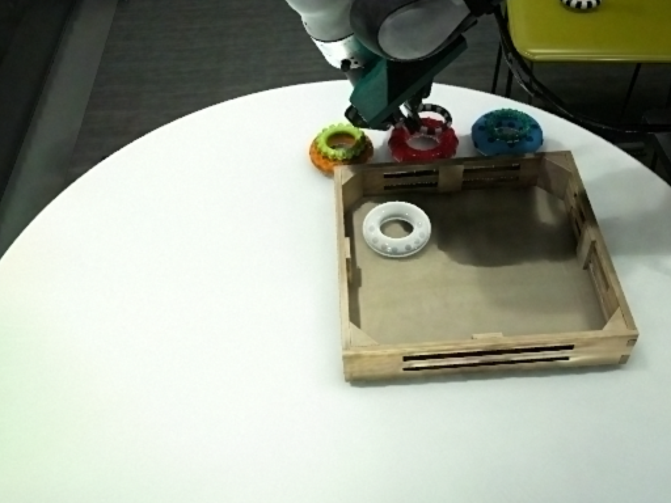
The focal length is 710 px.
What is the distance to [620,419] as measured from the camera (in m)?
0.708

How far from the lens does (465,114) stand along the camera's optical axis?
1037 mm

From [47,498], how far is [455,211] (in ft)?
1.844

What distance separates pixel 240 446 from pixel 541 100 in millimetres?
468

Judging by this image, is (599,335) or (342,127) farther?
(342,127)

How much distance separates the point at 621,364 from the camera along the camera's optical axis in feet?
2.458

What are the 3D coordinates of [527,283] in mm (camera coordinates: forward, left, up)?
(825, -224, -37)

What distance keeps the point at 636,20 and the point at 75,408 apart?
1.599 metres

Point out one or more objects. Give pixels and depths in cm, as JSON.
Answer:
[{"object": "white ring", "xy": [378, 242], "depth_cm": 85.4}, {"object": "light green ring", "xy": [323, 139], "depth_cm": 96.7}, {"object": "teal green ring", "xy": [527, 129], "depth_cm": 95.4}, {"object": "wooden tray", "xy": [523, 229], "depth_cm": 88.0}]

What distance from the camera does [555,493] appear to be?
0.664 m

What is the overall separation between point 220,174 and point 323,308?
0.275m

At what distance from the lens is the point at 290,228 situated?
2.984ft

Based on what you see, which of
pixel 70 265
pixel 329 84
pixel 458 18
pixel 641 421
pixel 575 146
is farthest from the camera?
pixel 329 84

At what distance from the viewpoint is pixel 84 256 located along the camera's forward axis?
901 millimetres

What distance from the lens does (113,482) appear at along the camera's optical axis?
70.1 cm

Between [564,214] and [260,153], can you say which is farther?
[260,153]

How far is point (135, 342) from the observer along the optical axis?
0.809 meters

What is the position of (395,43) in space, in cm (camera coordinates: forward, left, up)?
(63.2, -5.3, 18.4)
